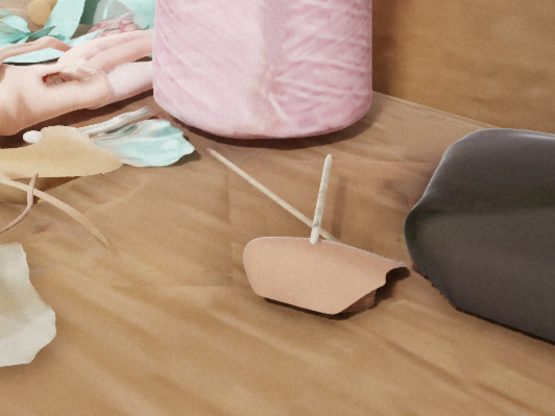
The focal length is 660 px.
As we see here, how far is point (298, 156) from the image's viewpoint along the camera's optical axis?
348 millimetres

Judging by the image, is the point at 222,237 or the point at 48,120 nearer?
the point at 222,237

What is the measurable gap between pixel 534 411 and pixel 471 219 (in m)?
0.070

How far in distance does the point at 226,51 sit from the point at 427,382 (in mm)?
184

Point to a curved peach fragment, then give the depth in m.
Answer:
[350,280], 0.234 m

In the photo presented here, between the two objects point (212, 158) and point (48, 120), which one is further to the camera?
point (48, 120)

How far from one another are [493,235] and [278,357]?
0.088m

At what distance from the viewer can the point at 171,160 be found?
0.333m

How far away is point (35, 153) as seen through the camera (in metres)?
0.298

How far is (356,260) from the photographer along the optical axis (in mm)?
240

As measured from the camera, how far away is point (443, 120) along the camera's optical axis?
40.0 centimetres

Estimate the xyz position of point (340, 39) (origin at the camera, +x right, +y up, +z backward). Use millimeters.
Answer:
(32, 86, -329)

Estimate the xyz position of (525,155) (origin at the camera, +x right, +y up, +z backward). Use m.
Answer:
(0.109, 0.023, -0.286)

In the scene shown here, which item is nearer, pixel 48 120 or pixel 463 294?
pixel 463 294

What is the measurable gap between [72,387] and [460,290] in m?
0.132

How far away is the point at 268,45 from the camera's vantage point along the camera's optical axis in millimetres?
315

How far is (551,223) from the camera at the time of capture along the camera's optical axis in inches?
9.52

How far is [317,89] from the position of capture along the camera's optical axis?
0.333 m
